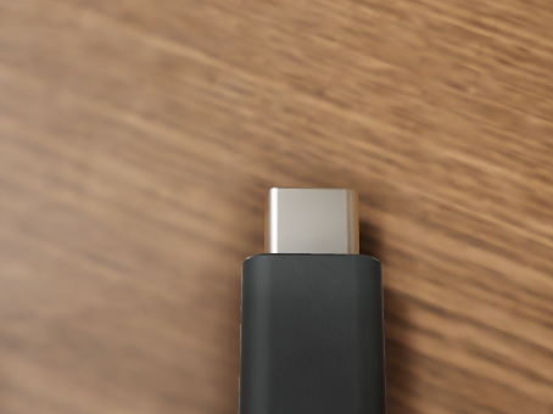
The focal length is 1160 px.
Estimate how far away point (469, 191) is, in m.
0.107
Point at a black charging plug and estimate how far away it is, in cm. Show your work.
Position in the image: (316, 329)
Edges: (240, 340), (384, 340)
Size in pixels = 384 - 240 = 144 px
Actual size ~ 1.2 cm
Depth = focal length * actual size / size in pixels = 1160 * 1.2 / 144 = 9.7 cm
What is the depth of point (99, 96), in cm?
11.1
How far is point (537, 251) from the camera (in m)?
0.105
